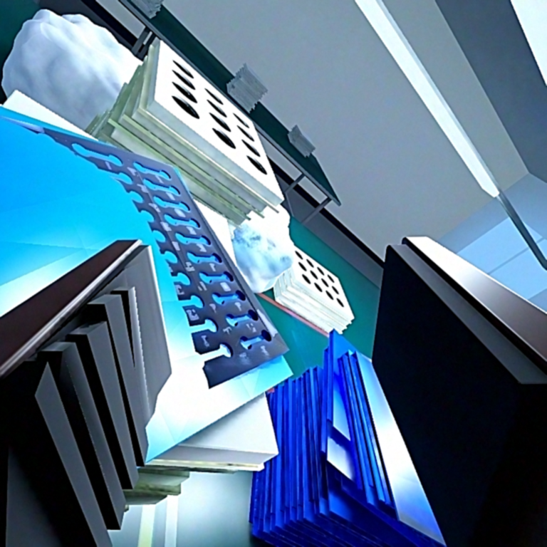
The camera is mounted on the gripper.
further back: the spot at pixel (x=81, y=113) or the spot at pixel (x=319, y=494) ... spot at pixel (x=81, y=113)
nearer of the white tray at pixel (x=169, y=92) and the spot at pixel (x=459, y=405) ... spot at pixel (x=459, y=405)
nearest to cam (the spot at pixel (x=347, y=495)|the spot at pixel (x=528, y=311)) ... spot at pixel (x=528, y=311)
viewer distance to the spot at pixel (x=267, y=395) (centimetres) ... 77.9
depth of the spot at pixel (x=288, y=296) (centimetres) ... 119.0
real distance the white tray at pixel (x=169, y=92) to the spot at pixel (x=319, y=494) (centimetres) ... 60.8
